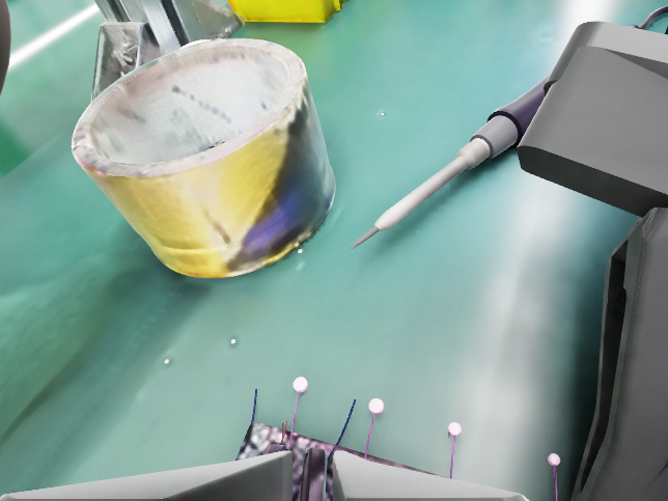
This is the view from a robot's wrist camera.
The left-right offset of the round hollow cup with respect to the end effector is 1.8 inches left.
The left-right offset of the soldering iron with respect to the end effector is 3.1 inches right.
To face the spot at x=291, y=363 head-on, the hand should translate 0.4 inches left and 0.8 inches up.
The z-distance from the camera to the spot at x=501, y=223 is 6.8 inches.
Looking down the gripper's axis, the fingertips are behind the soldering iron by 2.9 inches.
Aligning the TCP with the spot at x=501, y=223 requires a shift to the right.
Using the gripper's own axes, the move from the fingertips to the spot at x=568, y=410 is 2.9 inches right, 0.5 inches up and 0.6 inches forward.
